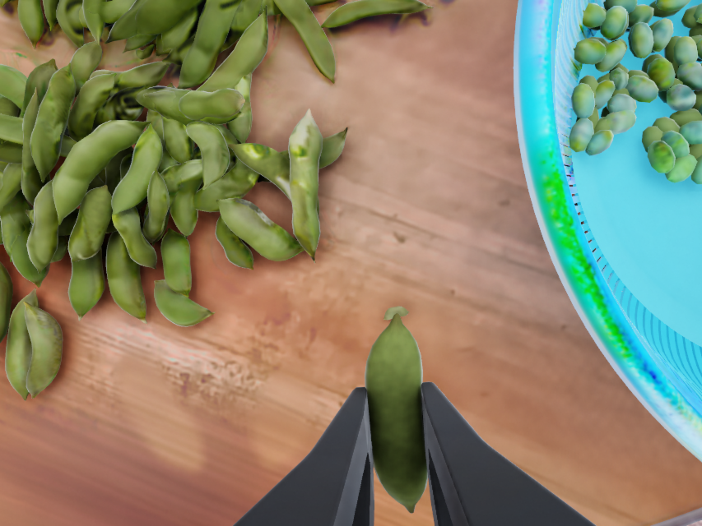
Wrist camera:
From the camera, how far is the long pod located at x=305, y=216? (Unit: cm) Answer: 19.8
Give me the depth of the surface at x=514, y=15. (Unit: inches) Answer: 8.4
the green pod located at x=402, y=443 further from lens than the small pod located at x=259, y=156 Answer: no
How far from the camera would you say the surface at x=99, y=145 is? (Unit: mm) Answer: 194
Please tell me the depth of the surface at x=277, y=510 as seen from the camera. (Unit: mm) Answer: 63
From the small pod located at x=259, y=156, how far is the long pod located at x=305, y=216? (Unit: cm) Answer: 3.2
